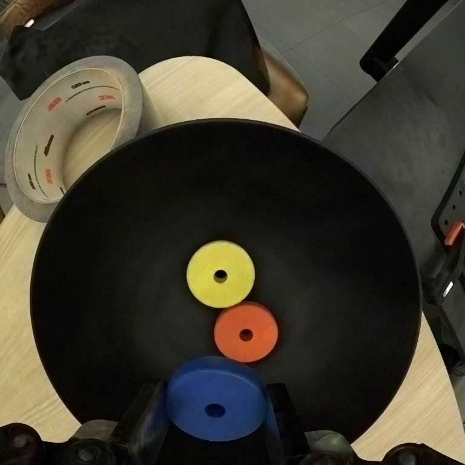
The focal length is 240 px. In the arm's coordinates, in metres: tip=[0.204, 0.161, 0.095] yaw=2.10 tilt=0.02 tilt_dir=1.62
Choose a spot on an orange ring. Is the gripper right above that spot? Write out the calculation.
Orange ring: pixel (227, 339)
Where the gripper would land: (220, 344)
Gap right in the image ≈ 0.005 m
Gap up in the image ≈ 0.003 m
Image right, in the arm's axes = (cos(yaw), sin(yaw)) = (cos(2.10), sin(2.10)) = (-0.505, 0.863)
Image up, in the arm's axes = (-sin(yaw), cos(yaw)) = (-0.863, -0.505)
Move = gap right × image right + gap up × image up = 0.005 × (-0.505, 0.863) + 0.003 × (-0.863, -0.505) = (-0.005, 0.003) m
New position = tip + move = (0.204, 0.161) + (-0.005, 0.003) = (0.199, 0.164) m
Length of the move = √((-0.005)² + 0.003²) = 0.006 m
Lined up (within 0.02 m)? 0.006 < 0.02, so yes
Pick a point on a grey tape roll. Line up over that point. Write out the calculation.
Grey tape roll: pixel (66, 106)
Where the gripper would land: (220, 344)
Gap right in the image ≈ -0.101 m
Gap up in the image ≈ 0.145 m
Image right, in the arm's axes = (cos(yaw), sin(yaw)) = (cos(2.10), sin(2.10)) = (-0.505, 0.863)
Image up, in the arm's axes = (-sin(yaw), cos(yaw)) = (-0.863, -0.505)
Move = gap right × image right + gap up × image up = -0.101 × (-0.505, 0.863) + 0.145 × (-0.863, -0.505) = (-0.074, -0.160) m
New position = tip + move = (0.204, 0.161) + (-0.074, -0.160) = (0.130, 0.001) m
Length of the move = √((-0.074)² + (-0.160)²) = 0.176 m
Already lined up (within 0.02 m)? 0.176 ≥ 0.02, so no
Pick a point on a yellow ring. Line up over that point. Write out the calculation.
Yellow ring: pixel (210, 258)
Where the gripper would land: (220, 344)
Gap right in the image ≈ -0.004 m
Gap up in the image ≈ 0.050 m
Image right, in the arm's axes = (cos(yaw), sin(yaw)) = (cos(2.10), sin(2.10)) = (-0.505, 0.863)
Image up, in the arm's axes = (-sin(yaw), cos(yaw)) = (-0.863, -0.505)
Move = gap right × image right + gap up × image up = -0.004 × (-0.505, 0.863) + 0.050 × (-0.863, -0.505) = (-0.041, -0.029) m
New position = tip + move = (0.204, 0.161) + (-0.041, -0.029) = (0.163, 0.132) m
Length of the move = √((-0.041)² + (-0.029)²) = 0.050 m
Already lined up (within 0.02 m)? 0.050 ≥ 0.02, so no
